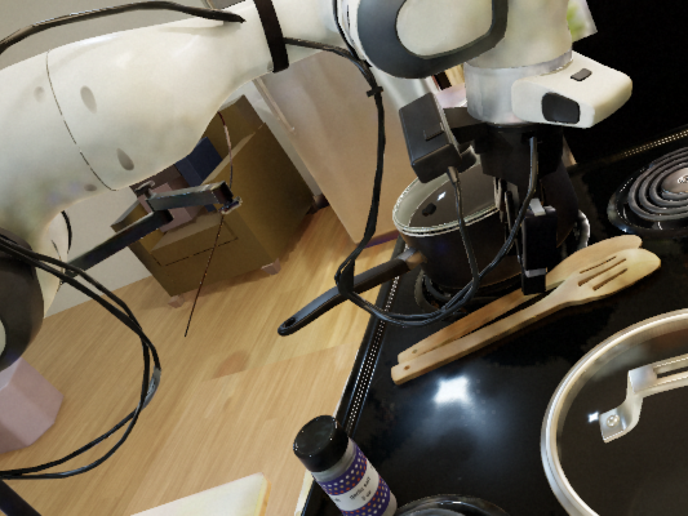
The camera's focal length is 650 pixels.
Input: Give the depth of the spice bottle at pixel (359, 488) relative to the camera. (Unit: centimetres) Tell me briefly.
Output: 55.9 centimeters or so.
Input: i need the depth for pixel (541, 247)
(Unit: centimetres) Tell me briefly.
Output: It's about 56.3 centimeters away.
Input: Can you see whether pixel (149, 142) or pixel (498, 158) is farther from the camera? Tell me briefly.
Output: Pixel (498, 158) is farther.
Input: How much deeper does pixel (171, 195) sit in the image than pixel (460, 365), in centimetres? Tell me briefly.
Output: 37.3 centimeters behind.
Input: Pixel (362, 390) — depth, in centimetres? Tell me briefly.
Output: Estimated at 76.0 centimeters.
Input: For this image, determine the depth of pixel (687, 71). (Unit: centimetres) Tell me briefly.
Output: The camera is 86.2 centimeters from pixel (687, 71).
